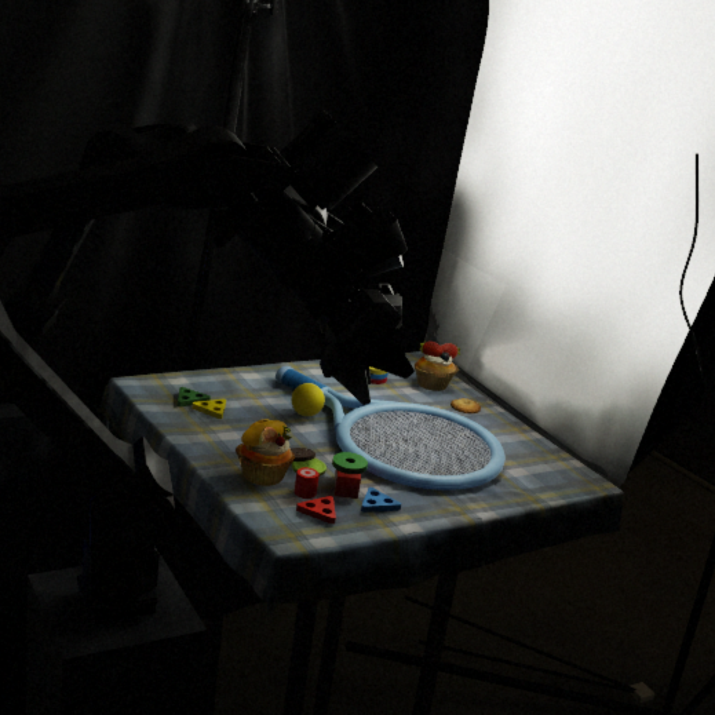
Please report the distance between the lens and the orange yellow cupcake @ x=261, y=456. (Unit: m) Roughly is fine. 1.3 m.
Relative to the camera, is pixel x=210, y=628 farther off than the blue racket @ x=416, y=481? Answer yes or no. Yes.
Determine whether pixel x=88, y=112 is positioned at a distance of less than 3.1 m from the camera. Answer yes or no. Yes.
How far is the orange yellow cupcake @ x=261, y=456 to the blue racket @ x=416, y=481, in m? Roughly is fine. They're about 0.2 m apart.
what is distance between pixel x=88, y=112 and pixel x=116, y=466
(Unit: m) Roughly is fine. It's about 0.9 m.
